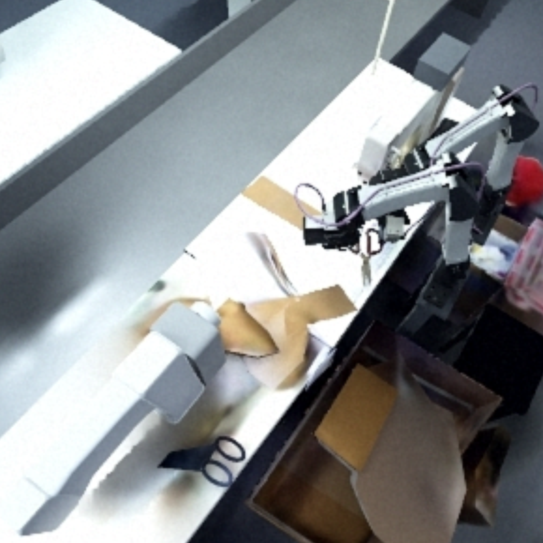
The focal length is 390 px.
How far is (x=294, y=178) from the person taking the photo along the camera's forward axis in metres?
1.398

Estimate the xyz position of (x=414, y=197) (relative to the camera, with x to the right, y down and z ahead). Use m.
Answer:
(0.309, -0.151, 0.846)

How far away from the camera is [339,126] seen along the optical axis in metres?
1.547

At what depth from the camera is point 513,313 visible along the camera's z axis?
5.495 feet

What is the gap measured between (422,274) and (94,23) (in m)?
1.717

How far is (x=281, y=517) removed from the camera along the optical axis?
1165 mm

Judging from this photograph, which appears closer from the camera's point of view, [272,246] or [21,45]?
[272,246]

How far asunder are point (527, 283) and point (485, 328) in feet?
1.131

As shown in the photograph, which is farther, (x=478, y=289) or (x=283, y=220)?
(x=478, y=289)

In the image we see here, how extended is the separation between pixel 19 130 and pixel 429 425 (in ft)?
5.437

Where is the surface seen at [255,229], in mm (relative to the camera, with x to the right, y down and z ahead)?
(-41, -123, 1285)

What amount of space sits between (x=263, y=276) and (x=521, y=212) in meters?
1.551

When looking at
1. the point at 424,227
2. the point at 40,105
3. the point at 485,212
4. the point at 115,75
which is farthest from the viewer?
the point at 424,227

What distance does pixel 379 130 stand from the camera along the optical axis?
1174 mm

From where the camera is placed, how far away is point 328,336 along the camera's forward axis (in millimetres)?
1094

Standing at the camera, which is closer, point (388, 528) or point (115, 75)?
point (388, 528)

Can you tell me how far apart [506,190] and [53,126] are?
1.487m

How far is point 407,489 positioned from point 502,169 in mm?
963

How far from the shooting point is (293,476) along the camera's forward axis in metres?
1.236

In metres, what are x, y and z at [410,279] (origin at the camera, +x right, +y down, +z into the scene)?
(0.724, 0.050, 1.966)

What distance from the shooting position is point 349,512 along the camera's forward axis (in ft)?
3.855

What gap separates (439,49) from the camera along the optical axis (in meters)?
1.286

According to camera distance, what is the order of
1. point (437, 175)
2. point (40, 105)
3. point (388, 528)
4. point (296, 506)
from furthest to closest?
1. point (40, 105)
2. point (296, 506)
3. point (388, 528)
4. point (437, 175)
